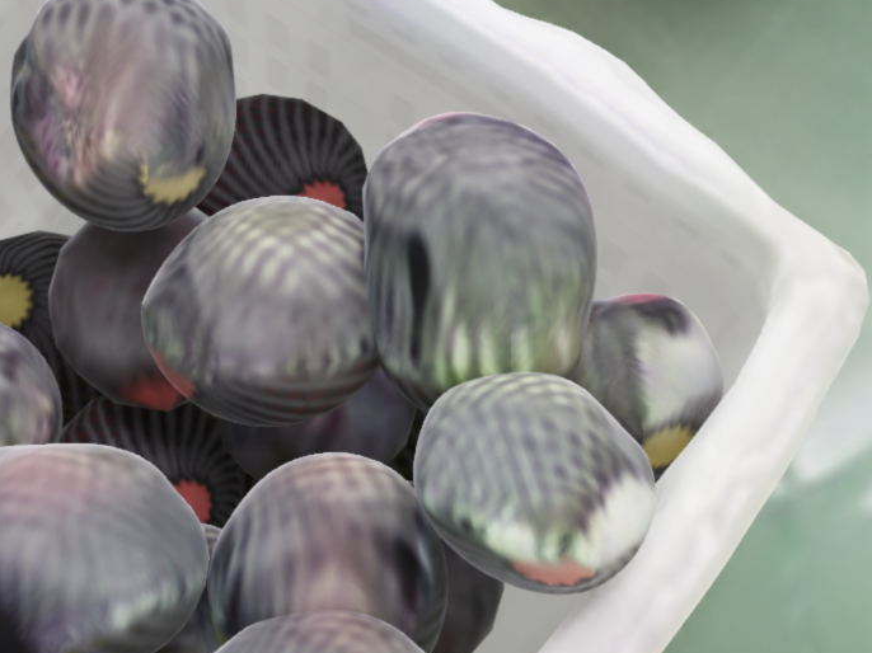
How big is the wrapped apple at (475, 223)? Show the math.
Physical size: about 10.1 cm
Endpoints: (458, 111), (499, 373)
Size in the image = sqrt((499 - 458)^2 + (373 - 111)^2) = 265 px
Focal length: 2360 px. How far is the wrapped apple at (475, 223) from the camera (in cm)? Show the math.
Depth = focal length * physical size / size in the image = 2360 * 10.1 / 265 = 89.9 cm
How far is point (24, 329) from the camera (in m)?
0.988
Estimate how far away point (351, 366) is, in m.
0.856
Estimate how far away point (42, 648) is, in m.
0.820
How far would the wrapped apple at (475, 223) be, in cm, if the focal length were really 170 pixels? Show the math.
Depth = focal length * physical size / size in the image = 170 * 10.1 / 265 = 6.5 cm
